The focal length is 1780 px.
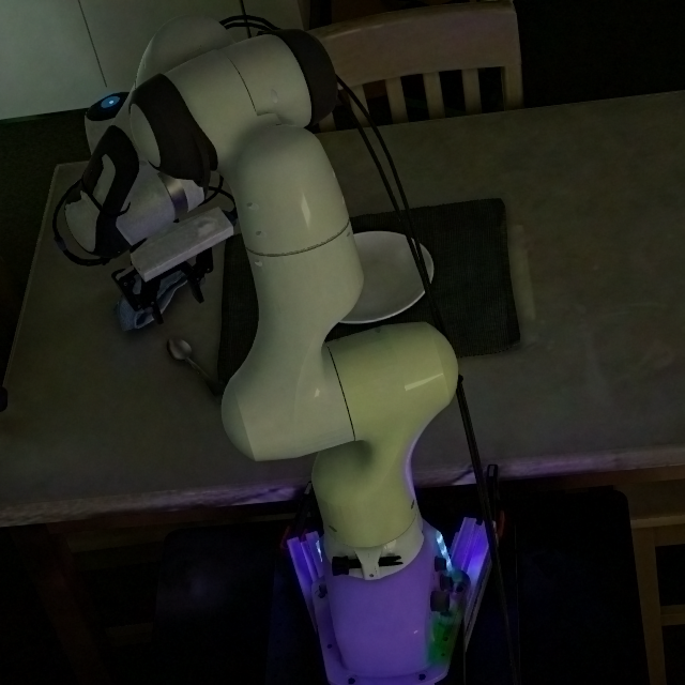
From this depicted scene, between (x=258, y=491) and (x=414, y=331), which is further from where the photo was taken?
(x=258, y=491)

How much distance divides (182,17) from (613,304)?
862mm

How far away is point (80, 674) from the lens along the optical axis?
106.17 inches

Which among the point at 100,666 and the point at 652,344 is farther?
the point at 100,666

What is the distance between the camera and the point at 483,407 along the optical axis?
2.378 meters

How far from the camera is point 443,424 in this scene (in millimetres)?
2368

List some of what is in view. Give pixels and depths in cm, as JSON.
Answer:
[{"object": "silver utensil", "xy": [176, 352], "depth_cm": 255.7}]

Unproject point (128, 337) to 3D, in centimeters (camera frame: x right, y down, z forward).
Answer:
(-31.2, -0.7, 260.3)

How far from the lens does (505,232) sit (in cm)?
262.1

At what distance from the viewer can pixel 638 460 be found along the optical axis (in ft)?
7.484

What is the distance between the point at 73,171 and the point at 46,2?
136.7cm

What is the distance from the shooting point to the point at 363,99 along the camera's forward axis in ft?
9.583

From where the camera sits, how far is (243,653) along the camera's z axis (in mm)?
2184

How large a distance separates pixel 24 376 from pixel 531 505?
783 mm

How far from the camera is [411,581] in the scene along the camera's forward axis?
2.011 metres

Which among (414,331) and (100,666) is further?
(100,666)

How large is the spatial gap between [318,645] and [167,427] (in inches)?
19.30

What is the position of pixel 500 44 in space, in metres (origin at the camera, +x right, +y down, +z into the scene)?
(0.253, -0.477, 2.856)
